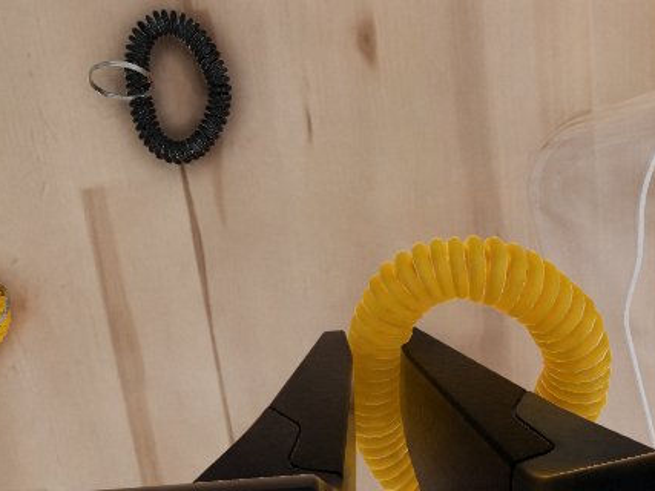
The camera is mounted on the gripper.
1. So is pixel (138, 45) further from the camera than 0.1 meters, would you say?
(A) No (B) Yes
(B) Yes
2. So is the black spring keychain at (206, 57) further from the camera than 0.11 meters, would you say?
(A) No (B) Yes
(B) Yes
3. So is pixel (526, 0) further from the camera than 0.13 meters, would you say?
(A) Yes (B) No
(A) Yes
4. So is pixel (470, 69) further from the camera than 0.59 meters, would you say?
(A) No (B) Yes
(A) No
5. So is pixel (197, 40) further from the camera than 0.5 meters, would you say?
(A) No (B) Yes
(A) No
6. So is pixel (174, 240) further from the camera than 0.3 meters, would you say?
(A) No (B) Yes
(A) No
